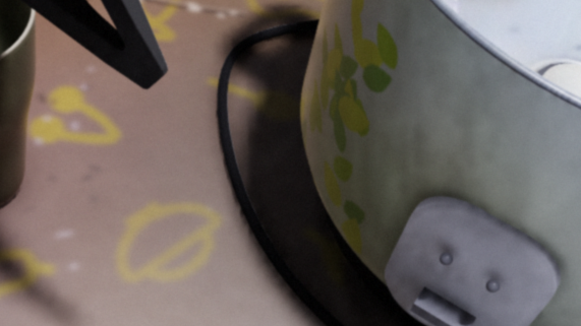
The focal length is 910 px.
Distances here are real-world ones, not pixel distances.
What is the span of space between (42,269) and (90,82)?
0.126 m

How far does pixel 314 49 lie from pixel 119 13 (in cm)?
15.8

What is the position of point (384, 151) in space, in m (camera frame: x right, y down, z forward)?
(0.036, -0.004, 0.360)

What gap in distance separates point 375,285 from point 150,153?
0.469 ft

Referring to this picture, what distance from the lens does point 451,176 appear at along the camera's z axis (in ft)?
1.103

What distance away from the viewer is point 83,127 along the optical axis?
19.48 inches

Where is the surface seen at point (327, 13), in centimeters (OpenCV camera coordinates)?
(1.5, -6.4, 39.6)

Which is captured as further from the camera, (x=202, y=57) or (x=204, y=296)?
(x=202, y=57)

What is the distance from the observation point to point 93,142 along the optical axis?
489mm

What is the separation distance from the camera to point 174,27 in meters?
0.552

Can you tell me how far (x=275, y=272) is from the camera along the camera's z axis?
18.03 inches

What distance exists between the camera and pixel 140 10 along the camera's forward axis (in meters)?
0.279

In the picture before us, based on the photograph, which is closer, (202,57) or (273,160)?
(273,160)

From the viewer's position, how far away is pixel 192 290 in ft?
1.456

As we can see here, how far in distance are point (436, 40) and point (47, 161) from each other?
0.811ft

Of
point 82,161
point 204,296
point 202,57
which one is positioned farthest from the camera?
point 202,57

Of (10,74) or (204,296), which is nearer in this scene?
(10,74)

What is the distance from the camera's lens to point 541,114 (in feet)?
0.965

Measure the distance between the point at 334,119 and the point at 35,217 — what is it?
0.552ft

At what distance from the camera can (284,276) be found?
45.1 cm

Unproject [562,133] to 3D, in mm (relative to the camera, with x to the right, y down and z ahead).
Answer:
(85, -9, 294)

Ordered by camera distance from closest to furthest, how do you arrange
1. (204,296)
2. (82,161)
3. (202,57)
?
(204,296) → (82,161) → (202,57)

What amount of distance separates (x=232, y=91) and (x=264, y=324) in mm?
151
